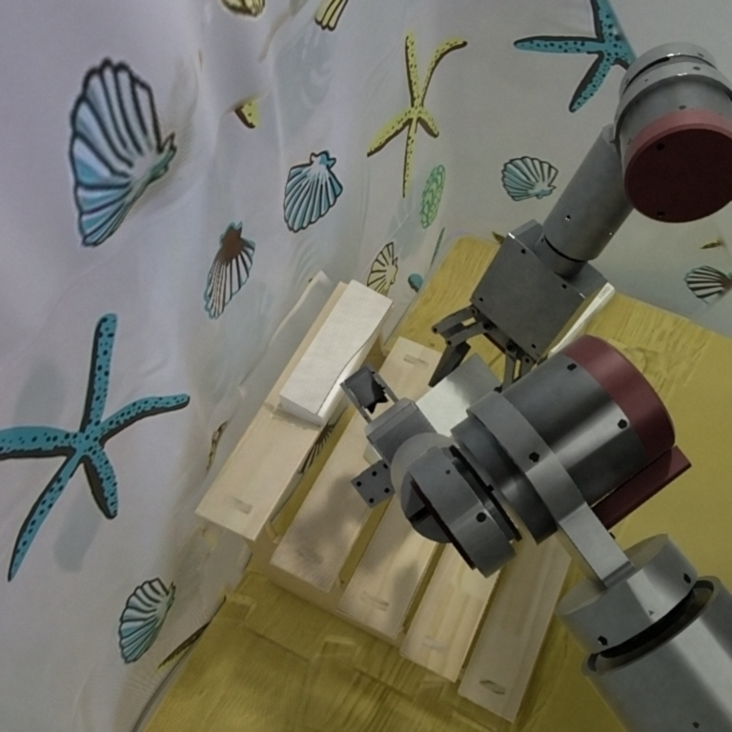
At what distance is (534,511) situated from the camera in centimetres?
31.2

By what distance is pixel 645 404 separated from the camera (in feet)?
1.021

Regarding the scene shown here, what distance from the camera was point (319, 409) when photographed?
731 mm

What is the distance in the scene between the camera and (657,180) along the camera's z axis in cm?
42.1

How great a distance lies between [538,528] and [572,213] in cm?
29.7

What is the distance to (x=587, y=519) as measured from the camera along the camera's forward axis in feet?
1.026

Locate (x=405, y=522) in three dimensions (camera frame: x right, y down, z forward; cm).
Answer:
(4.4, 17.3, 81.2)

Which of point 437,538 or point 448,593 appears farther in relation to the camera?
point 448,593

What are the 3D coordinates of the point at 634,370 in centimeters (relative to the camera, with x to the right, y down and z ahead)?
(11.4, 0.2, 31.3)

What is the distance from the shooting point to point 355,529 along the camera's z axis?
2.458ft

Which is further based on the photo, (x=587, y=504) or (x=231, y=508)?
(x=231, y=508)

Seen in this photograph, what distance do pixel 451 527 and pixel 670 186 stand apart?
0.812ft

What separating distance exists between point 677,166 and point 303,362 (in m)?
0.426

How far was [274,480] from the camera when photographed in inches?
28.32

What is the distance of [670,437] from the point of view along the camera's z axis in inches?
12.61

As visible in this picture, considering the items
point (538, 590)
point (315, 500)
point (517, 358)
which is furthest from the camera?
point (538, 590)

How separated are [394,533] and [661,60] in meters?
0.534

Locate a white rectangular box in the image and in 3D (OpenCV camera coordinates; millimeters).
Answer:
[343, 326], at (-24, -42, 775)
